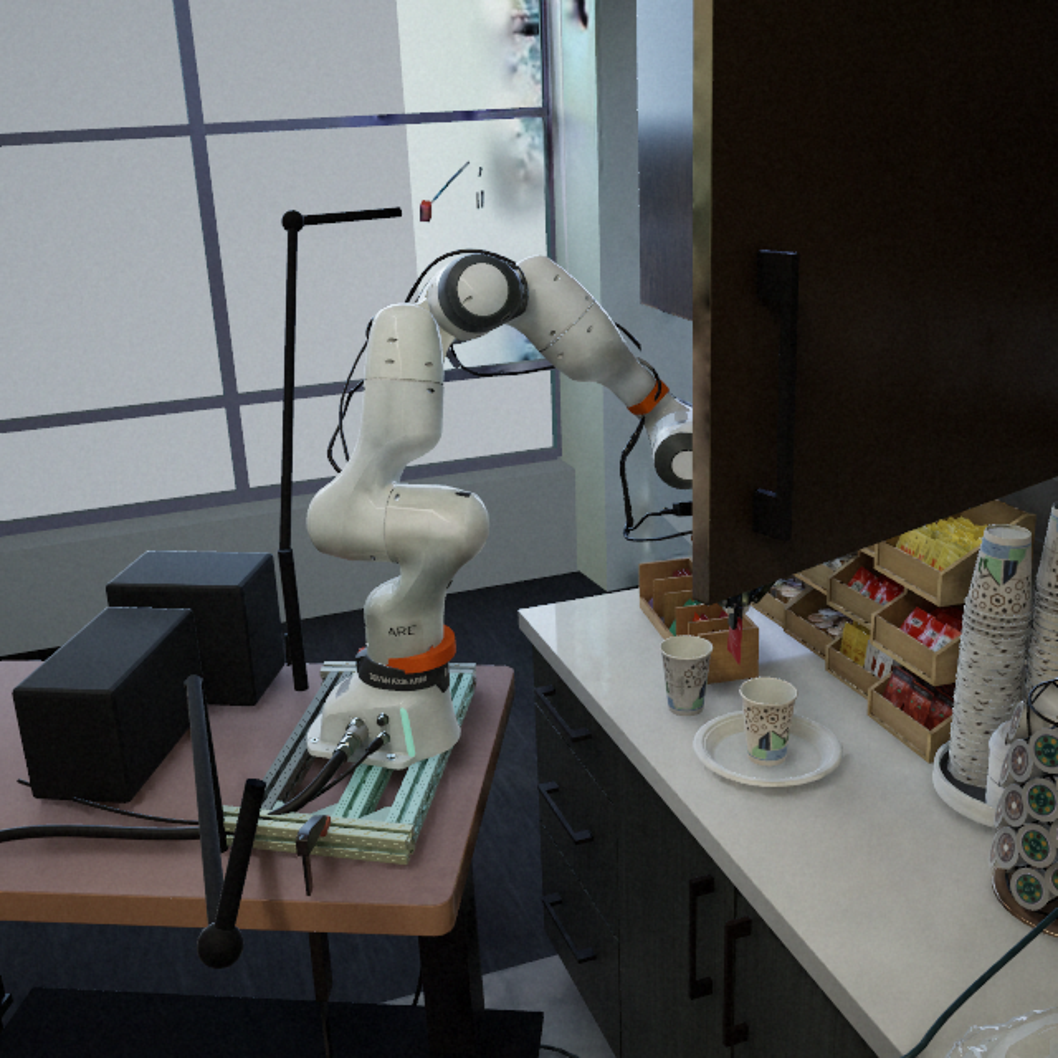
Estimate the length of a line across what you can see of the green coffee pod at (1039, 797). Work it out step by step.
Physical size ≈ 4.8 cm
Edges: (1039, 779), (1039, 819)
Apparent size = 819 − 779 = 40 px
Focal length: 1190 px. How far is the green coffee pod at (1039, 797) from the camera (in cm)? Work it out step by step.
Distance = focal length × physical size / apparent size = 1190 × 4.8 / 40 = 142.8 cm
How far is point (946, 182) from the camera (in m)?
0.97
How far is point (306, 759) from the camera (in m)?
1.76
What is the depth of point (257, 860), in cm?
156.6
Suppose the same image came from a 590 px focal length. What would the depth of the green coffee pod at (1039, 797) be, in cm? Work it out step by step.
Distance = focal length × physical size / apparent size = 590 × 4.8 / 40 = 70.8 cm
